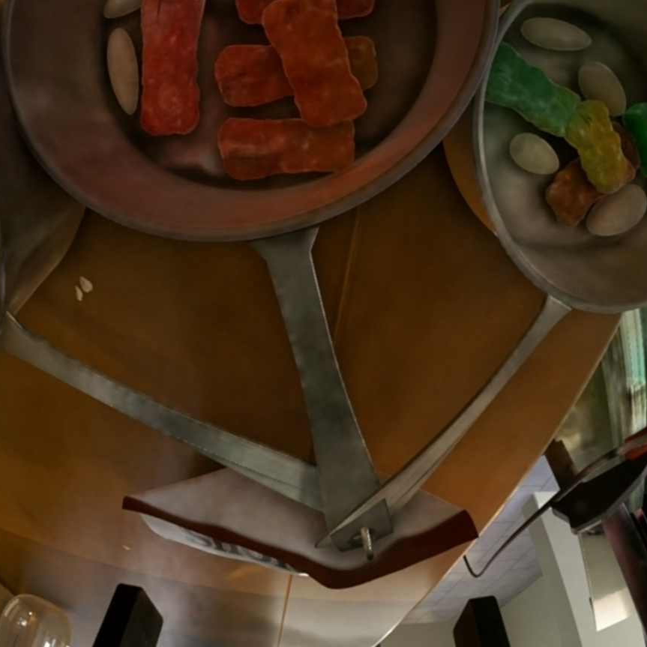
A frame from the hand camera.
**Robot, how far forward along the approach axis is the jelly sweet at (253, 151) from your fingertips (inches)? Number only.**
0.4

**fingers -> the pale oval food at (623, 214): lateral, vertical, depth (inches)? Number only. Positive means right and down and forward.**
2.9, -4.0, 0.5

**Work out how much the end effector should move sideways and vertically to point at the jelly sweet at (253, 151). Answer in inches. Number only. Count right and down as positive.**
-0.3, -4.2

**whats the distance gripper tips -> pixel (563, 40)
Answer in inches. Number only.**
5.7

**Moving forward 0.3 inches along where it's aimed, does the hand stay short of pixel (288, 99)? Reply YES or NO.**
YES

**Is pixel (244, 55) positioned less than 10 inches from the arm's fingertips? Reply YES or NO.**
YES

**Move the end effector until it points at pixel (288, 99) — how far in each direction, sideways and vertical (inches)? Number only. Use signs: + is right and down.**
0.0, -4.7

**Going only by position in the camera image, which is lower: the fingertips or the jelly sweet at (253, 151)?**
the fingertips

